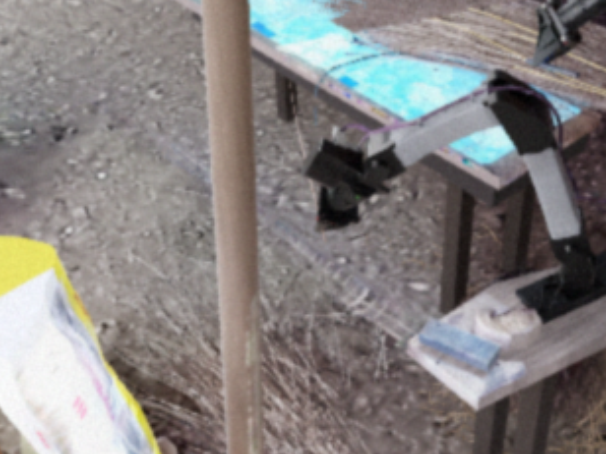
sensor-to-wooden pole @ 233,109 distance - 1.52 m
sensor-to-surface at 392,32 distance - 2.53 m
sensor-to-surface at 254,227 distance - 1.67 m
sensor-to-surface at 231,370 distance - 1.84 m
sensor-to-surface at 89,415 distance - 1.95 m
sensor-to-surface at 467,18 distance - 2.52 m
depth reading for the surface at 394,130 - 1.77 m
